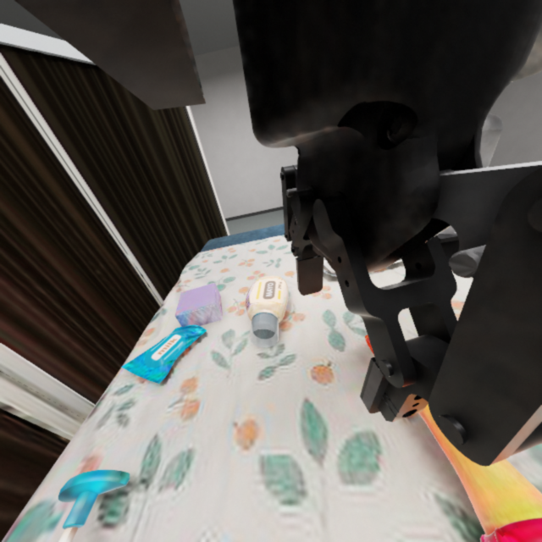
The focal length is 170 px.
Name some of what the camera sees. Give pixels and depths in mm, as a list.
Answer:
- blue packet (163, 358): 254 mm
- purple block (201, 312): 309 mm
- sauce bottle (262, 291): 315 mm

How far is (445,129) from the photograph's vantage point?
0.036 metres

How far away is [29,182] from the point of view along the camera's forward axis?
41.7 centimetres

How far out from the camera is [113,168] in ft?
2.114

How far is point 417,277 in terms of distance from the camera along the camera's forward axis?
0.063 metres

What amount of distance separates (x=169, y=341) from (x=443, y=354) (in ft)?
1.062

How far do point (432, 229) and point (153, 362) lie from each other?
1.093 feet

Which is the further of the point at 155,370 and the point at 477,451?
the point at 155,370

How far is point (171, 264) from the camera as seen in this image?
2.843 ft

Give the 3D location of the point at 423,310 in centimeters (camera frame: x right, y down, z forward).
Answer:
(5.5, 1.4, 6.2)

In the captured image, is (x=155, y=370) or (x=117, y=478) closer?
(x=117, y=478)

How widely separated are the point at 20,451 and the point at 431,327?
567 mm

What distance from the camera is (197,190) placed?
0.907 meters

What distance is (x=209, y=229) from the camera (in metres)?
0.999

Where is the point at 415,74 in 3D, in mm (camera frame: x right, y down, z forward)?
(27, -36, 32)

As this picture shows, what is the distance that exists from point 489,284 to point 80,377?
0.619m

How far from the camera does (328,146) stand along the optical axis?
63 millimetres

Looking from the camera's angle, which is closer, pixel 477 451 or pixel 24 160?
pixel 477 451
